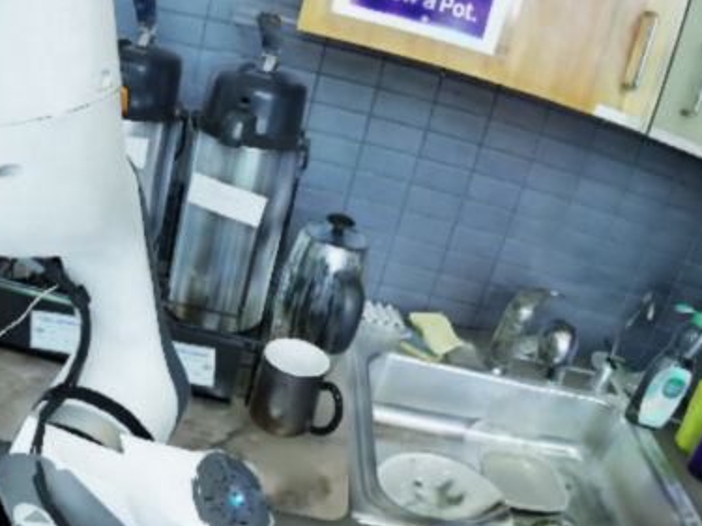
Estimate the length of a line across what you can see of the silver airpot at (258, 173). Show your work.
Real size ≈ 15.0 cm
Edge pixels: (189, 164), (297, 179)
Apparent size = √((297 - 189)² + (179 - 164)²) = 109 px
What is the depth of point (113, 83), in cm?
29.6
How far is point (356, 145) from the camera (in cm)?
111.3
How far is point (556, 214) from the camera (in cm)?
114.5
